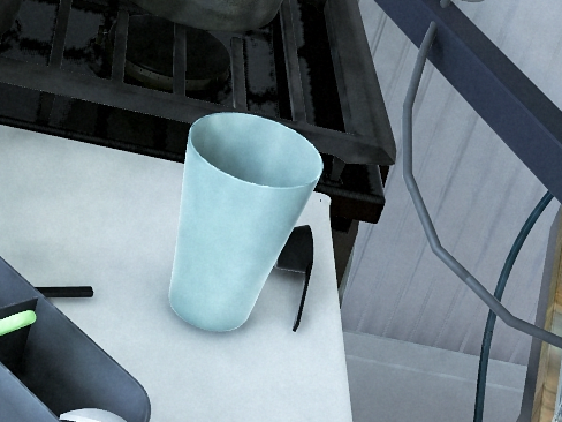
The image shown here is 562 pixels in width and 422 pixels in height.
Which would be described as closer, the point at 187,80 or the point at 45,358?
the point at 45,358

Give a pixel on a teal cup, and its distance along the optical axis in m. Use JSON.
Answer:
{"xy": [223, 219], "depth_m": 0.908}

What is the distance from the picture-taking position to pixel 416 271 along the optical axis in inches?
88.87

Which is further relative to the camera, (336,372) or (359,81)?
(359,81)

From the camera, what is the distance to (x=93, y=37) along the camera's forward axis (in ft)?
4.432

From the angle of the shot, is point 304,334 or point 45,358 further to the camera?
point 304,334

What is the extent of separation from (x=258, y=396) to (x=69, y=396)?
0.267 metres

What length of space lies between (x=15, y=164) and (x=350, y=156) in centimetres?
27.1

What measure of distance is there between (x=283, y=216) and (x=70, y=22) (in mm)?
527

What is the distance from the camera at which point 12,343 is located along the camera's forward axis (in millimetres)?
686

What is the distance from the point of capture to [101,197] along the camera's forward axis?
3.511 feet

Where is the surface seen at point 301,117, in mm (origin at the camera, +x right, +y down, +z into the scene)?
(16, -77, 1182)

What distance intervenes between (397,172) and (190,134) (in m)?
1.264

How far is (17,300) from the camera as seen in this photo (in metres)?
0.693

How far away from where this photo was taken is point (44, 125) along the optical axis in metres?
1.141

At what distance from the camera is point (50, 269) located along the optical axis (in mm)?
979

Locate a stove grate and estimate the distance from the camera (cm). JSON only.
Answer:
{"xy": [366, 106], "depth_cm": 123.3}

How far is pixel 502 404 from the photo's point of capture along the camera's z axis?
238.5cm

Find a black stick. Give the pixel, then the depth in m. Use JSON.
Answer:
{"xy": [51, 291], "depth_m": 0.951}

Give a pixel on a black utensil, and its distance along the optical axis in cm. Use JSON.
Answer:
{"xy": [303, 255], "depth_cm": 103.7}

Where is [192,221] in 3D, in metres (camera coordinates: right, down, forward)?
(-0.056, 0.007, 0.925)
